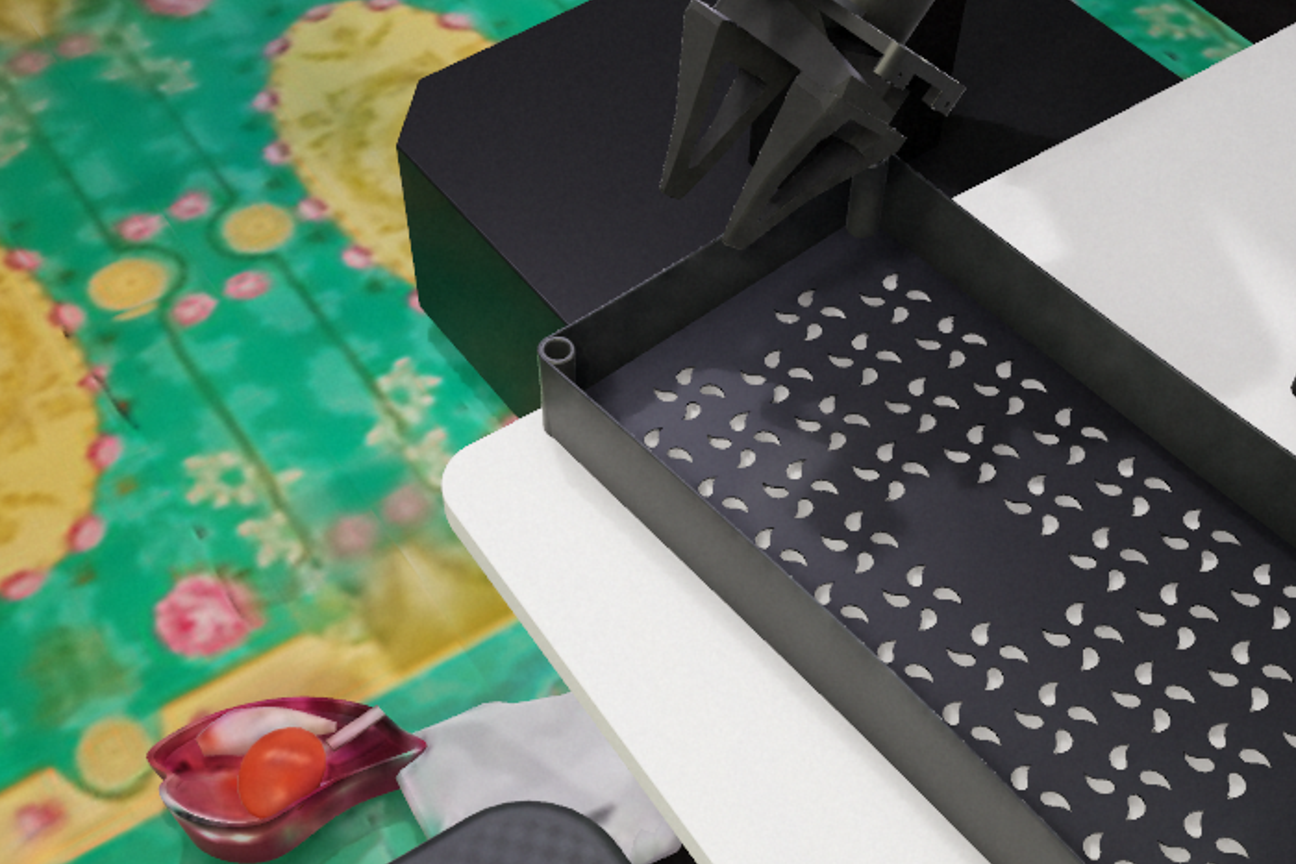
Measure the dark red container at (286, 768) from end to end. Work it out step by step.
Physical size: about 17.9 cm
Edge pixels: (177, 822), (379, 707)
Apparent size = sqrt((379 - 177)^2 + (822 - 707)^2) = 232 px
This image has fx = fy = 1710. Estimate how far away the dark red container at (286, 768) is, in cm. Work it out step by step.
Depth = focal length * physical size / apparent size = 1710 * 17.9 / 232 = 131.9 cm
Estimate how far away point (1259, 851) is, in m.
0.595
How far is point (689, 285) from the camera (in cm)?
73.1
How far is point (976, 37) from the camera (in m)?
1.550
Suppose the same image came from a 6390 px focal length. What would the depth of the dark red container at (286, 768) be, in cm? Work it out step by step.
Depth = focal length * physical size / apparent size = 6390 * 17.9 / 232 = 493.0 cm
